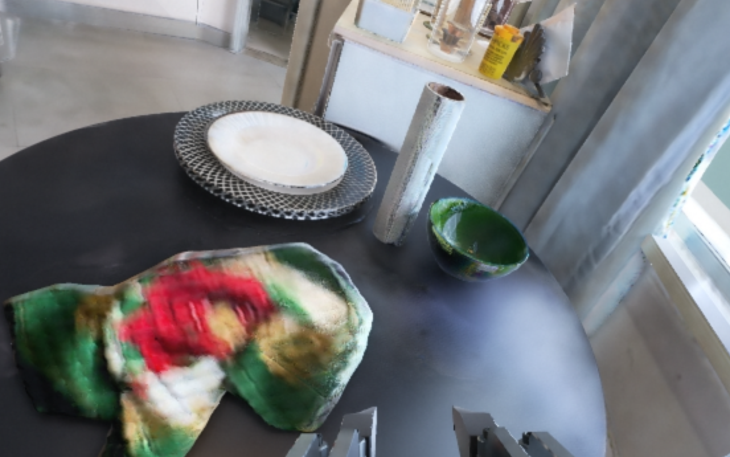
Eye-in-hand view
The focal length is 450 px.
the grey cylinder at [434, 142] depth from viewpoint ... 49.4cm.
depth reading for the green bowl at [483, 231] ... 61.1cm.
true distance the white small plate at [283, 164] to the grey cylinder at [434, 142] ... 22.5cm.
